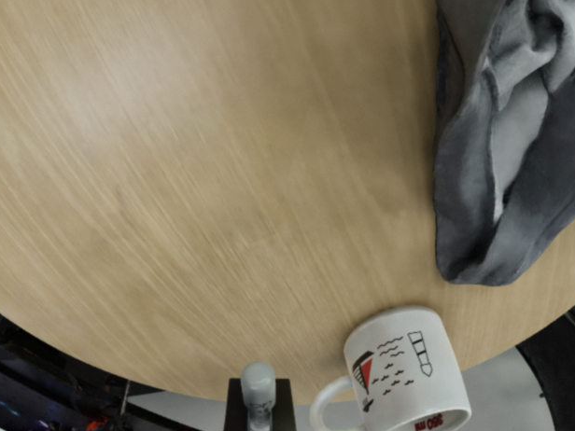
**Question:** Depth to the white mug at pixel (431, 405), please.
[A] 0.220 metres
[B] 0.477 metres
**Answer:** A

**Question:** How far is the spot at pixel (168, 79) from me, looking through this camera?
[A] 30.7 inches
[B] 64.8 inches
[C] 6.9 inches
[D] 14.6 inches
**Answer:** C

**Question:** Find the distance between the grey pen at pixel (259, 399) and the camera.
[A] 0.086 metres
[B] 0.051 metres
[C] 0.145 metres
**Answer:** A

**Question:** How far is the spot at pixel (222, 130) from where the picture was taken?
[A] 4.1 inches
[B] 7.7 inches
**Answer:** B

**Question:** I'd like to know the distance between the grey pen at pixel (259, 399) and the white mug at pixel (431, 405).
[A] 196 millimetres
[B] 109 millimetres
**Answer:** A

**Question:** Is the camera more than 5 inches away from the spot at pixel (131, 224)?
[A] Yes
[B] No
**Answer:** A

